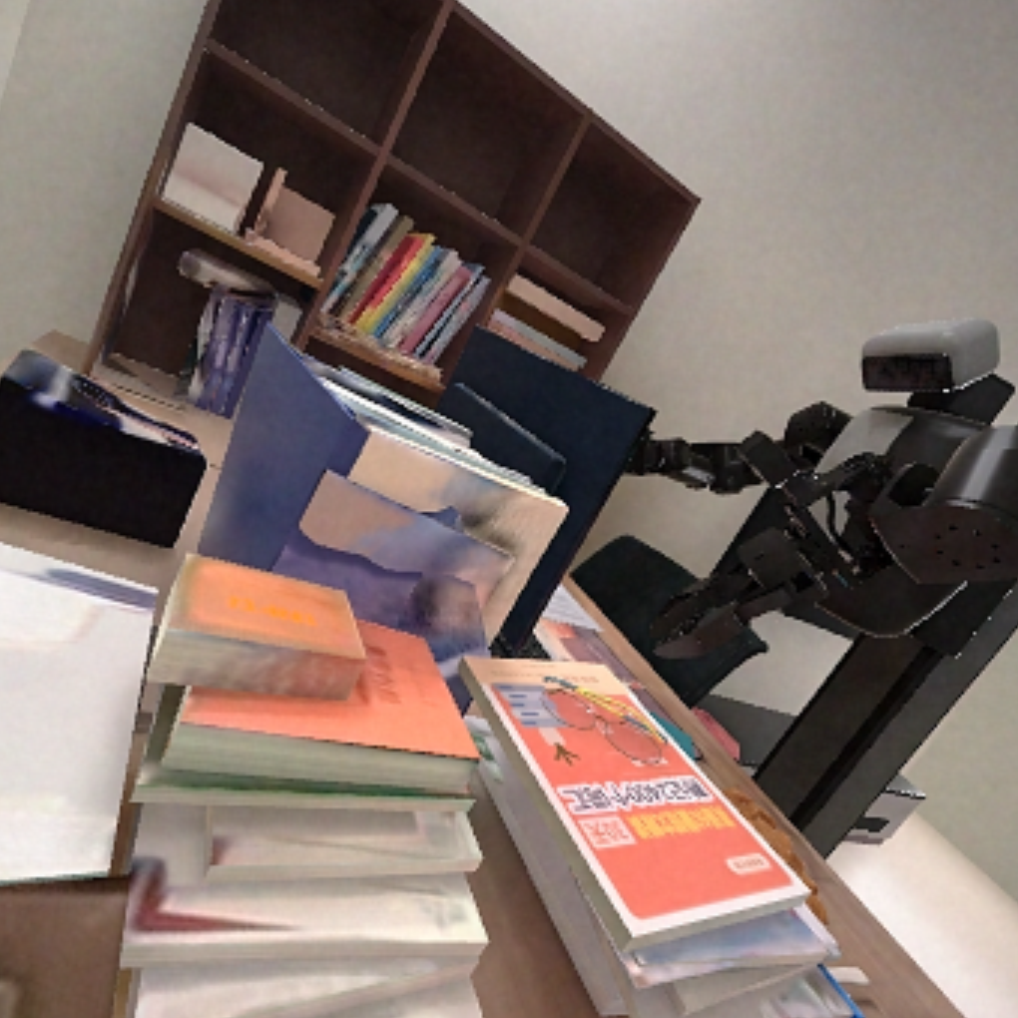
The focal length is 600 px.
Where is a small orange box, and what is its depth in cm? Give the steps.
Position in the image: (244, 624)
Edge pixels: (165, 616), (365, 666)
Span in the image = √((365 − 165)² + (666 − 616)²) = 206 px
Actual span ≈ 12.4 cm
Distance from the camera = focal length × actual span ÷ span in the image = 600 × 12.4 ÷ 206 = 36.1 cm
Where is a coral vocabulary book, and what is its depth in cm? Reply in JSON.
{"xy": [666, 851], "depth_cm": 43.0}
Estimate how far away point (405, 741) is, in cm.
38.8
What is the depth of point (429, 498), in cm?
49.2
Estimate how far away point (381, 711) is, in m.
0.405
